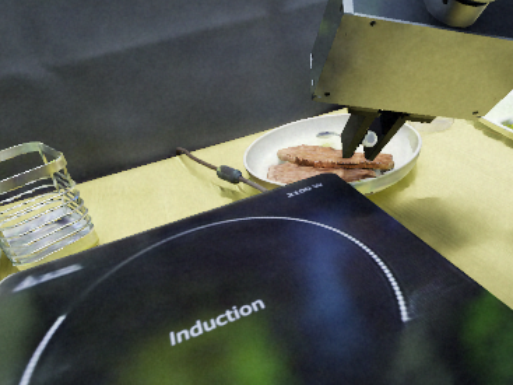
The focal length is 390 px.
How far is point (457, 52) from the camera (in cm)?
25.3
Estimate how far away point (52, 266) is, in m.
0.299
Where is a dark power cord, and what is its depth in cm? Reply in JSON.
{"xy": [229, 174], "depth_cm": 44.1}
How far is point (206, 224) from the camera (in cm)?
32.0
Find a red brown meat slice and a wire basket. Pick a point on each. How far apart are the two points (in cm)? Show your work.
Red brown meat slice: pixel (301, 158), depth ≈ 47.3 cm
Wire basket: pixel (49, 227), depth ≈ 44.0 cm
Difference in the image plane ≈ 29.5 cm
Depth difference = 47.3 − 44.0 = 3.3 cm
Distance = √(difference in the image plane² + depth difference²) = √(29.5² + 3.3²) = 29.7 cm
